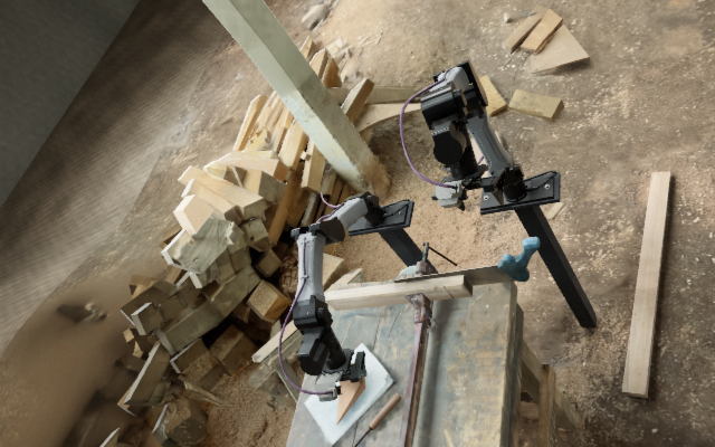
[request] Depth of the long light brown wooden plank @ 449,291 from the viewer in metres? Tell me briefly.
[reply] Depth: 1.49 m.
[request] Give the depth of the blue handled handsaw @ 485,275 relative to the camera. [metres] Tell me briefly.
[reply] 1.45 m from the camera.
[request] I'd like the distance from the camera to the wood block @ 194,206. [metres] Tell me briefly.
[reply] Estimated at 1.92 m.
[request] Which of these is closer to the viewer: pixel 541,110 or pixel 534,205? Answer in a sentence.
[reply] Pixel 534,205 is nearer.
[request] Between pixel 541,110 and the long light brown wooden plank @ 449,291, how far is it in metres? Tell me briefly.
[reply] About 1.72 m apart.
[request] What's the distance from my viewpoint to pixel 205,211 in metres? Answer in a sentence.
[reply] It's 1.95 m away.
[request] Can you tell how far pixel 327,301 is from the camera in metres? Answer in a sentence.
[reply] It's about 1.66 m away.
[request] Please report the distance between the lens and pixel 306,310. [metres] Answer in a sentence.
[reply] I'd estimate 1.42 m.
